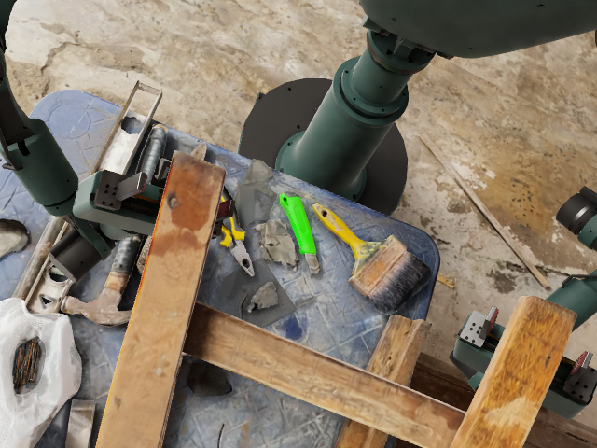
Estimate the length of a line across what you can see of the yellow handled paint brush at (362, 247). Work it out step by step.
Physical size ≈ 22.3 cm
Edge pixels: (321, 205), (411, 297)
Size in pixels = √((411 - 321)² + (297 - 205)²) = 129 px
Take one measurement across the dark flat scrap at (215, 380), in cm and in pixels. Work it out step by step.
Physical size ≈ 6.7 cm
Edge pixels: (187, 380), (231, 380)
Size in pixels = 231 - 187 = 44 px
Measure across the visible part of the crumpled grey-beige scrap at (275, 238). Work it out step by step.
Physical size ≈ 8.1 cm
Edge pixels: (269, 220), (283, 264)
Size in pixels = √((283 - 269)² + (264 - 220)²) = 46 px
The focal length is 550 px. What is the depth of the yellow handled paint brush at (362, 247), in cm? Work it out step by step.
Distance from the camera = focal length × physical size / size in pixels = 550 × 22.3 / 129 = 95.1 cm
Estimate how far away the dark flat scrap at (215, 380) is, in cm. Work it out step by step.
Distance from the camera = focal length × physical size / size in pixels = 550 × 6.7 / 44 = 83.8 cm
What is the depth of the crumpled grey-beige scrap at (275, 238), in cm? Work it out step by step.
Distance from the camera = focal length × physical size / size in pixels = 550 × 8.1 / 46 = 96.8 cm
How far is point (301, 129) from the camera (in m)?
1.521
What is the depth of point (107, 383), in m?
0.835
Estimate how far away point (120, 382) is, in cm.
50.3
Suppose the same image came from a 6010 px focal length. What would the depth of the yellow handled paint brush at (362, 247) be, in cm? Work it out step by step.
Distance from the camera = focal length × physical size / size in pixels = 6010 × 22.3 / 129 = 1038.9 cm
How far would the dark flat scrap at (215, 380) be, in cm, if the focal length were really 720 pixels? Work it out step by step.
Distance from the camera = focal length × physical size / size in pixels = 720 × 6.7 / 44 = 109.6 cm
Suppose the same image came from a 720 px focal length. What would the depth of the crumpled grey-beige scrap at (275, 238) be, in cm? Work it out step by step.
Distance from the camera = focal length × physical size / size in pixels = 720 × 8.1 / 46 = 126.8 cm
